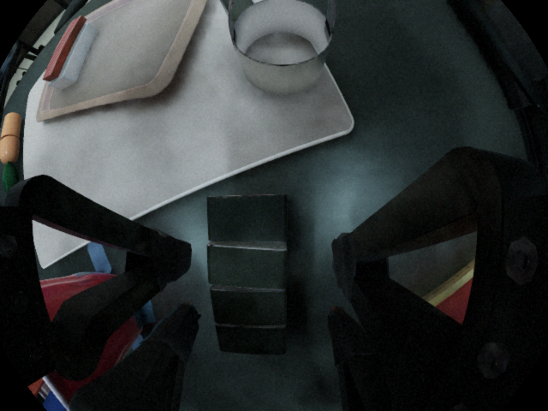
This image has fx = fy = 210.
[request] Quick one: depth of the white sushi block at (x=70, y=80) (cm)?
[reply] around 11.1 centimetres
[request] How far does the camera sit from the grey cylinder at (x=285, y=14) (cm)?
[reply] around 9.6 centimetres
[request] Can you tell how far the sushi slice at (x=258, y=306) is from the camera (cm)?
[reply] around 9.1 centimetres
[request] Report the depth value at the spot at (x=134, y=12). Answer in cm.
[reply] around 11.3 centimetres
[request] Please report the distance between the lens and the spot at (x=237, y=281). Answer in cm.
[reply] around 9.2 centimetres
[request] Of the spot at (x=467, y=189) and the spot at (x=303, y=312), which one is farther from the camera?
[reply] the spot at (x=303, y=312)
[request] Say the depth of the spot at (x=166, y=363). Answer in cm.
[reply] around 6.1 centimetres
